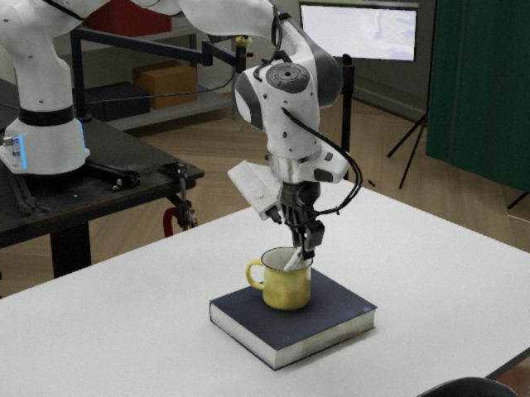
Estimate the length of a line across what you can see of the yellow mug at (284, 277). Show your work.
True span: about 12.3 cm
Edge pixels: (246, 274), (310, 280)
Span in pixels = sqrt((310 - 246)^2 + (280 - 274)^2) = 64 px
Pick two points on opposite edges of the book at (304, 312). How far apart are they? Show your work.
True span: about 24.9 cm
Edge pixels: (233, 339), (355, 294)
Span in pixels = sqrt((355 - 233)^2 + (339 - 294)^2) = 130 px
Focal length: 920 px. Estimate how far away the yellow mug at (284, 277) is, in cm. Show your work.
Distance from the camera = focal length * true span / span in pixels = 920 * 12.3 / 64 = 176.8 cm
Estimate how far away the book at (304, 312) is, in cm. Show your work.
Distance from the camera = focal length * true span / span in pixels = 920 * 24.9 / 130 = 176.2 cm
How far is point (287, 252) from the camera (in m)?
1.726
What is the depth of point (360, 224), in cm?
212.9
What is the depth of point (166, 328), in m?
1.701
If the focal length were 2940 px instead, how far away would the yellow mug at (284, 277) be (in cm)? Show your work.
Distance from the camera = focal length * true span / span in pixels = 2940 * 12.3 / 64 = 565.0 cm
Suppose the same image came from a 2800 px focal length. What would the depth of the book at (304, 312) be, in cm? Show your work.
Distance from the camera = focal length * true span / span in pixels = 2800 * 24.9 / 130 = 536.3 cm
